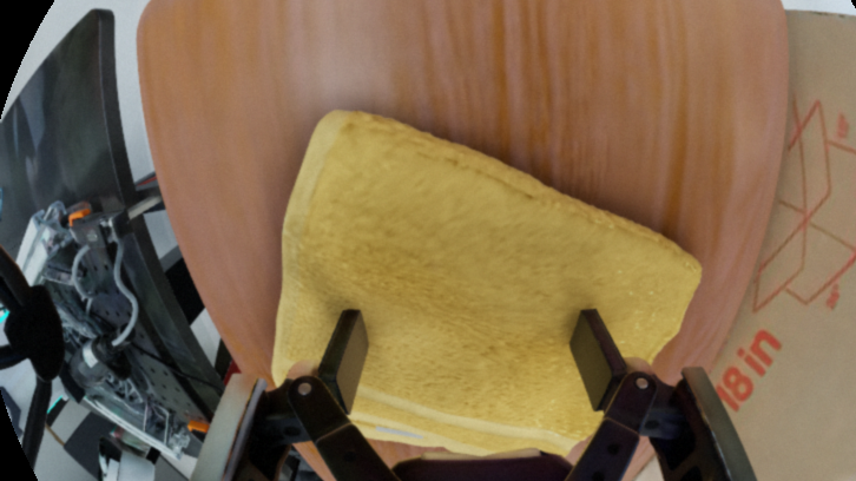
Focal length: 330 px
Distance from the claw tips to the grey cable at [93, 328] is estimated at 41cm.
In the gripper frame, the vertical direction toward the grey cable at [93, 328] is down.
